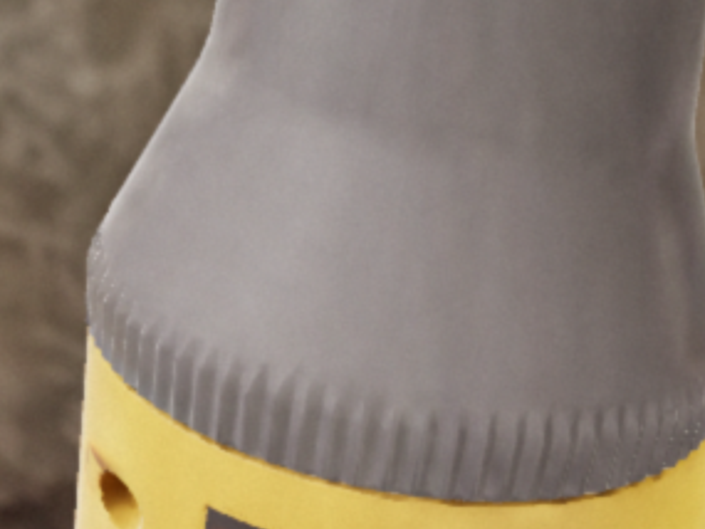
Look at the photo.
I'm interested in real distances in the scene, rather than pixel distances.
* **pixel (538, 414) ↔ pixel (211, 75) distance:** 3.8 cm
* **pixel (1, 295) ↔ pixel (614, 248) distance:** 9.3 cm
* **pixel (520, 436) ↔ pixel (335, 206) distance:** 2.1 cm
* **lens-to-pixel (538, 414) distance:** 8.9 cm
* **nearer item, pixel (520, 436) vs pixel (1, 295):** pixel (520, 436)
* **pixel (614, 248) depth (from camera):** 9.2 cm
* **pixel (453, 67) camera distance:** 8.7 cm
